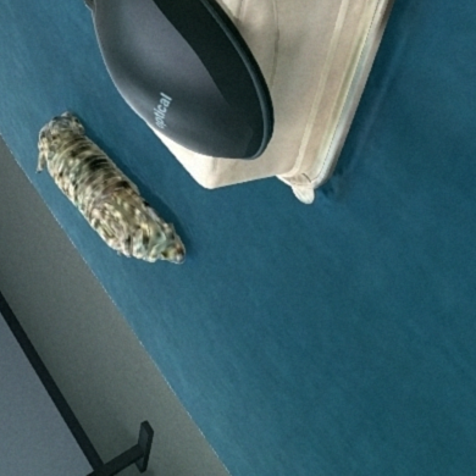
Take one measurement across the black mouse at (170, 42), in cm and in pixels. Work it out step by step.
Real span ≈ 5.1 cm
Opposite edges: (114, 84), (220, 5)
Span in pixels = √((220 − 114)² + (84 − 5)²) = 132 px
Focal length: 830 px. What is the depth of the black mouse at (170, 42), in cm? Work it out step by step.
Distance from the camera = focal length × real span / span in pixels = 830 × 5.1 / 132 = 32.1 cm
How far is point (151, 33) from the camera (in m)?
0.295
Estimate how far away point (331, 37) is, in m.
0.322
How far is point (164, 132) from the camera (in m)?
0.320
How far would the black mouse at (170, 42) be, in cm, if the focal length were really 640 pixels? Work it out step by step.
Distance from the camera = focal length × real span / span in pixels = 640 × 5.1 / 132 = 24.7 cm
